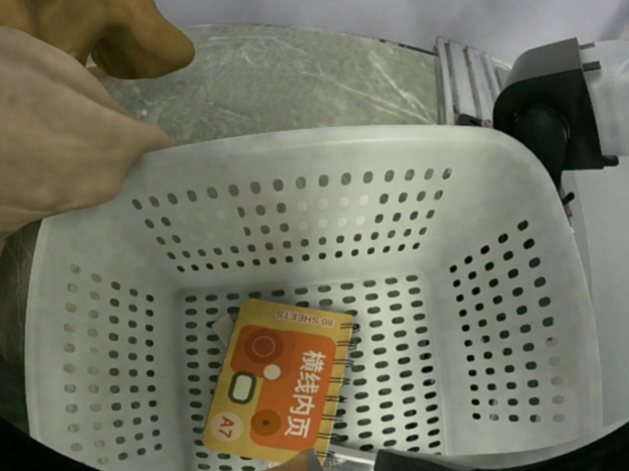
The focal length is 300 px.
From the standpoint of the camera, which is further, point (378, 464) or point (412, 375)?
point (412, 375)

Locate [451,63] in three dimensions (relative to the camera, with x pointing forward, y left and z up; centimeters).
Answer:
(33.4, -19.1, 24.1)

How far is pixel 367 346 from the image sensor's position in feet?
0.618

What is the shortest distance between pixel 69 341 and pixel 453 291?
0.737 ft

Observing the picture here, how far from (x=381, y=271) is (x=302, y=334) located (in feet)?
0.236

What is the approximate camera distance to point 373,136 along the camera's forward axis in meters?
0.120

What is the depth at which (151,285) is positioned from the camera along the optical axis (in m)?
0.176

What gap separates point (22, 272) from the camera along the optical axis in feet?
0.659

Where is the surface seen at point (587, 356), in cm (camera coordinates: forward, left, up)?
(8.4, -12.1, -5.3)

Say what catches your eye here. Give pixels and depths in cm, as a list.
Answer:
- grey plastic basket [499,204]: 14.1 cm

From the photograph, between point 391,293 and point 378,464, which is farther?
point 391,293

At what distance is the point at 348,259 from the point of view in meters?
0.190

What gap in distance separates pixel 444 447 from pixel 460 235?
0.494ft

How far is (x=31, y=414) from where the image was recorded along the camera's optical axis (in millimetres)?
71

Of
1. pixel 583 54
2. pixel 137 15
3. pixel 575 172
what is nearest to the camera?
pixel 583 54

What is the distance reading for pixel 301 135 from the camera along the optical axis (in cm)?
12.0

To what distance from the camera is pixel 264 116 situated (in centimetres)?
27.1

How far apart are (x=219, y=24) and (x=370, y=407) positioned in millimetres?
537
